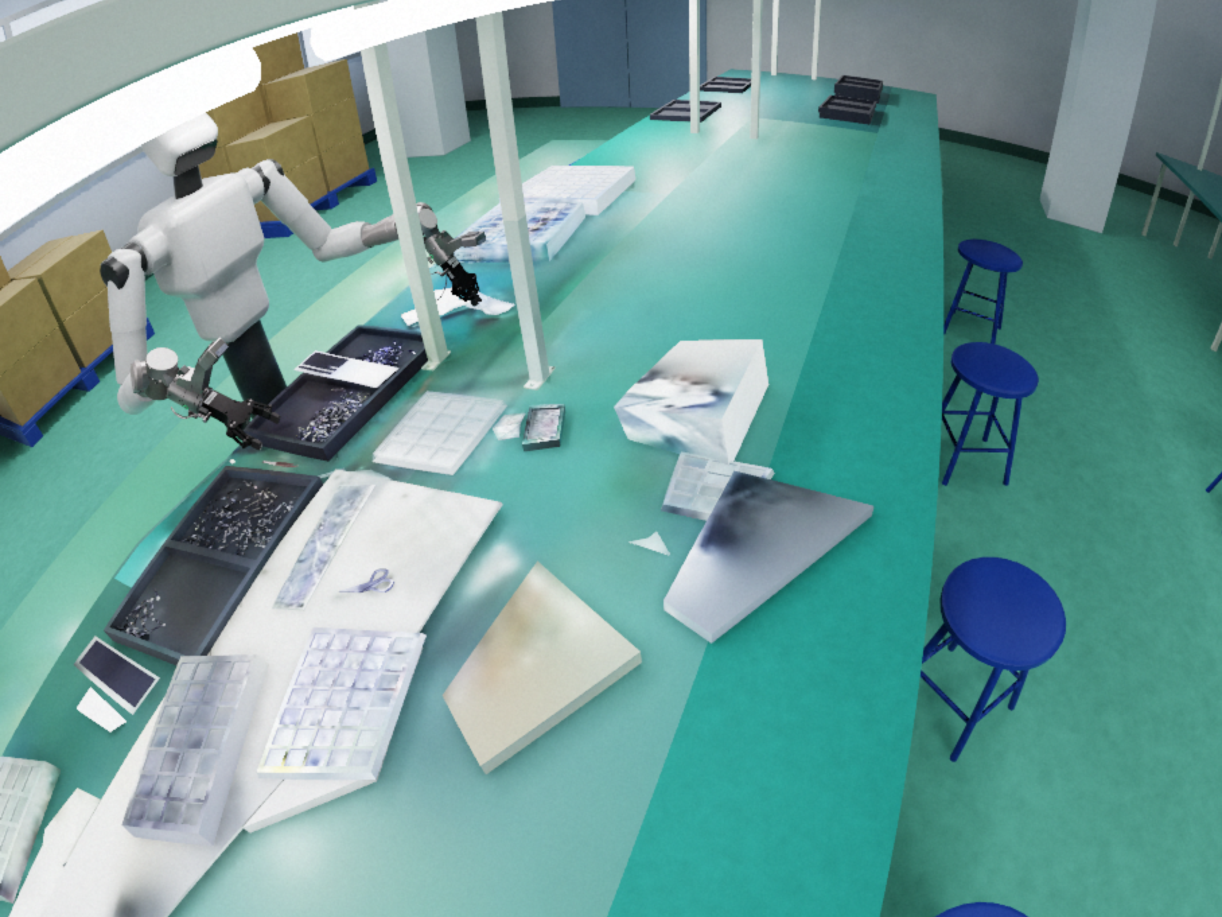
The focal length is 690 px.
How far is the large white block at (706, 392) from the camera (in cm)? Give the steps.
Real size ~ 24.5 cm
Edges: (644, 375), (757, 407)
Size in pixels = sqrt((757 - 644)**2 + (407 - 375)**2) = 117 px
Depth = focal length * real size / size in pixels = 690 * 24.5 / 117 = 144.5 cm
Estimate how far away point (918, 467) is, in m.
1.32
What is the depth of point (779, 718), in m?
0.96
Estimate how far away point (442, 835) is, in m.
0.84
